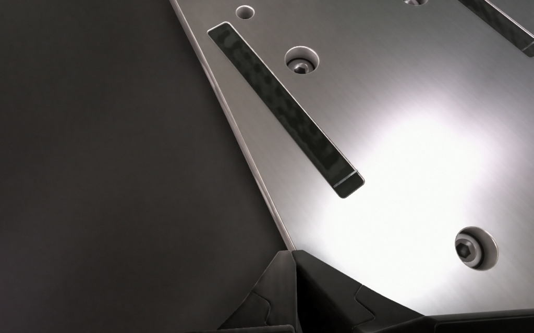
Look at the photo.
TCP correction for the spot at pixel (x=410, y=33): Right by 0.061 metres and up by 0.088 metres
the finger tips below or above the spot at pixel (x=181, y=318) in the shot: Above
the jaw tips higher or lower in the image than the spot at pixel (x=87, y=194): Lower
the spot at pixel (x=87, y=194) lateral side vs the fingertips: Left
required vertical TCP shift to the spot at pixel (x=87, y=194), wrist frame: Up by 0.016 metres
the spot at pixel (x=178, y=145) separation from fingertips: 0.076 metres
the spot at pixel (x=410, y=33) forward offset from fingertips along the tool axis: 0.052 metres
